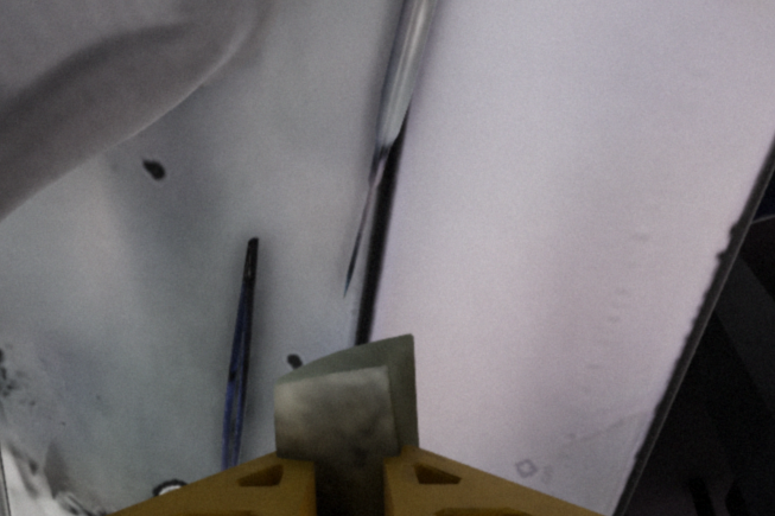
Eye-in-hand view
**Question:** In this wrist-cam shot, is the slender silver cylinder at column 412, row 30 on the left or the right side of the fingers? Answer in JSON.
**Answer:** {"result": "right"}

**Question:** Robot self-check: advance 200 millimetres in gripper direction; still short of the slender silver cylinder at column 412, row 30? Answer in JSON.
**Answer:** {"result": false}

